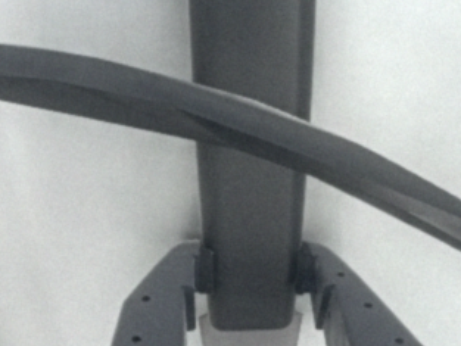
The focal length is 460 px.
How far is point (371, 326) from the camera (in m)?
0.076
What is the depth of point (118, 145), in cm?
9.2
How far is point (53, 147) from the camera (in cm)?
9.2
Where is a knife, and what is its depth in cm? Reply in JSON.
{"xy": [262, 245], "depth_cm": 9.5}
